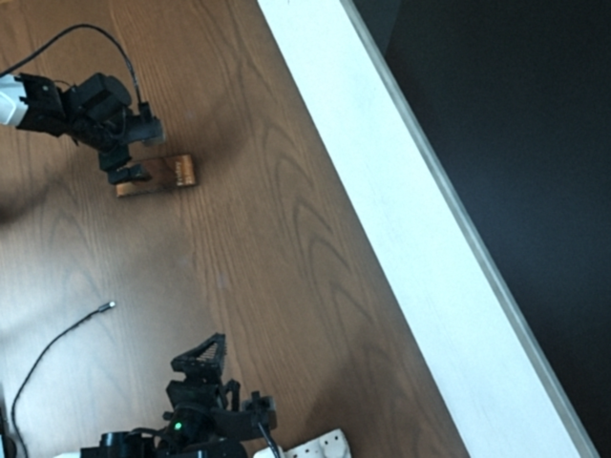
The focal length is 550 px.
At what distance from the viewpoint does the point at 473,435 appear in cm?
94.2

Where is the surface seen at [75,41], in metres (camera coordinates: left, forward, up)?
(0.534, 1.277, 0.436)

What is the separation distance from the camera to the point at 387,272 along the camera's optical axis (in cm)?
109.5

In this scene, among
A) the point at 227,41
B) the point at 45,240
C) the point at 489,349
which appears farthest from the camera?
the point at 227,41

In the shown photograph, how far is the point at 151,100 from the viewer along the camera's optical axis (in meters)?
1.229

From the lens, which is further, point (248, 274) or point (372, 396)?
point (248, 274)

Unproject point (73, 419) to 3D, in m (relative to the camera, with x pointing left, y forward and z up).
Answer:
(0.405, 0.958, -0.332)

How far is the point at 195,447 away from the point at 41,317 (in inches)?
22.16

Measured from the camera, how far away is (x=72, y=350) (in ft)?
3.291

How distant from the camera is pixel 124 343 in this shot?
1015 mm

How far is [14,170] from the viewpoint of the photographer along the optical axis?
1.136m

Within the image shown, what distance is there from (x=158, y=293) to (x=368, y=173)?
1.513ft

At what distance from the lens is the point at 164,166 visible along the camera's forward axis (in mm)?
1155

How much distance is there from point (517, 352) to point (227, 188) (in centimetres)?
67.0

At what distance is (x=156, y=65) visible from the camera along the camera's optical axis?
126.8 cm

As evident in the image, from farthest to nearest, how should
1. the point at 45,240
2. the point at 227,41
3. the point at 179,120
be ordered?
the point at 227,41 > the point at 179,120 > the point at 45,240

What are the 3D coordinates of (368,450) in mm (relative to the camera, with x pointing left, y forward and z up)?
(-111, 974, -393)

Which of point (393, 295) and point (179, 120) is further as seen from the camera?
point (179, 120)

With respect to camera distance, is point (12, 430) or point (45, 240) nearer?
point (12, 430)

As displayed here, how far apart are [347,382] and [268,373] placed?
0.146 metres

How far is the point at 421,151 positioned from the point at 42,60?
3.040 feet

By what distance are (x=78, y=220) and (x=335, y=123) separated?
55.2 centimetres

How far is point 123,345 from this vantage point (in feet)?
3.325
